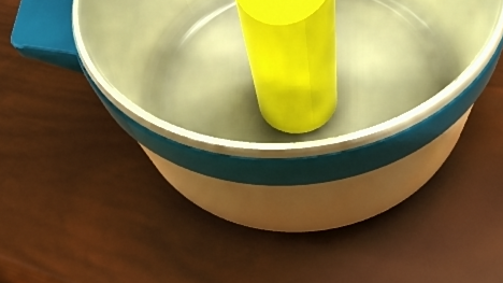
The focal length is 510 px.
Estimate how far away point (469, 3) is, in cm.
16.5
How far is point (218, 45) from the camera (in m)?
0.20
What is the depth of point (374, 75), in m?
0.19
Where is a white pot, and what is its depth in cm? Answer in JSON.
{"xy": [119, 1], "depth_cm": 16.7}
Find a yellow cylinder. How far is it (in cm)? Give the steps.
Position in the image: (289, 60)
Edge pixels: (245, 40), (336, 38)
Apparent span = sqrt((336 - 245)**2 + (40 - 38)**2) = 91 px
Real span ~ 2.7 cm
Distance from the camera = focal length * real span / apparent span = 510 * 2.7 / 91 = 15.1 cm
